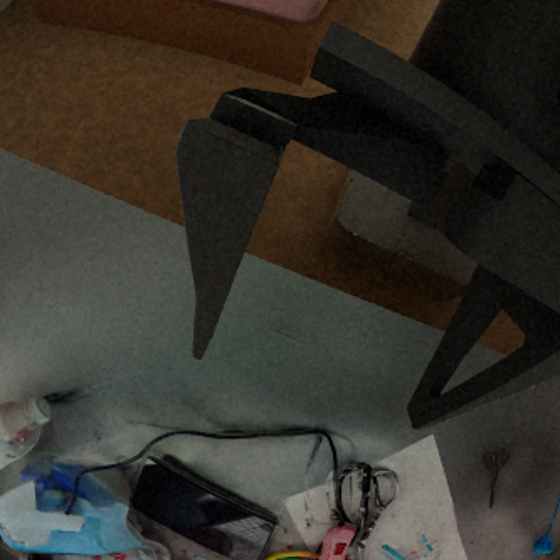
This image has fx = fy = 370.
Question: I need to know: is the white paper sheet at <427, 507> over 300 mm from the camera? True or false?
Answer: True.

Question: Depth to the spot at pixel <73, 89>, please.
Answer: Approx. 1264 mm.

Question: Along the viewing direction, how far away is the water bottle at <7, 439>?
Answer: Approx. 282 mm.

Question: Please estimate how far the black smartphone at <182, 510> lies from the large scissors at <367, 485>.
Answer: Approx. 198 mm.

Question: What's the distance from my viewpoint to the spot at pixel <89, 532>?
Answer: Approx. 274 mm.

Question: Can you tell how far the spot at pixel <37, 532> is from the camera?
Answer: Approx. 242 mm.

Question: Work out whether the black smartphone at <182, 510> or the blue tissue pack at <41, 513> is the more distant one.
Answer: The black smartphone.

